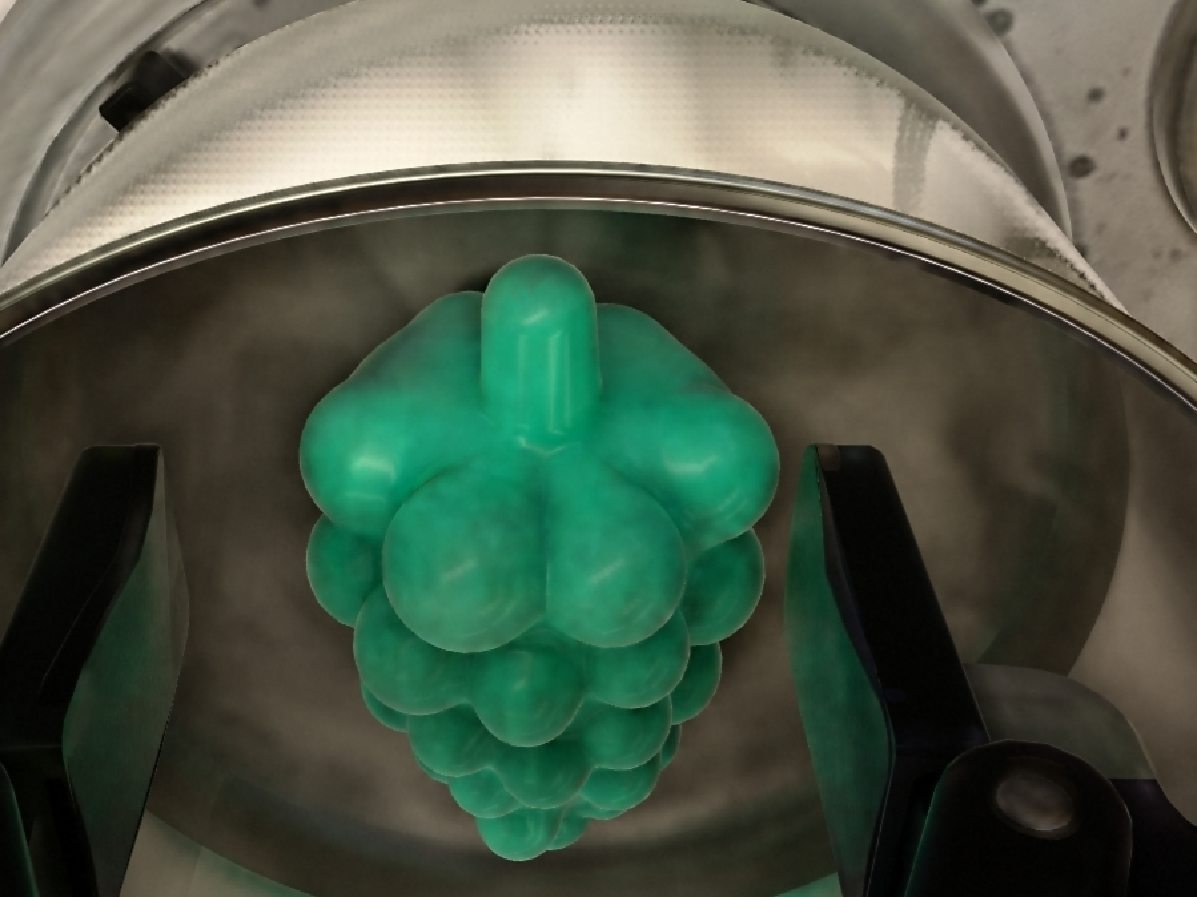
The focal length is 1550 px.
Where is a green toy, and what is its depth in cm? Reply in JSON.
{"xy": [570, 572], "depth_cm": 12.9}
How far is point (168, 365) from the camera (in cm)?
16.5
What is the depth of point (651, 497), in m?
0.136
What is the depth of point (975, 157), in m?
0.123
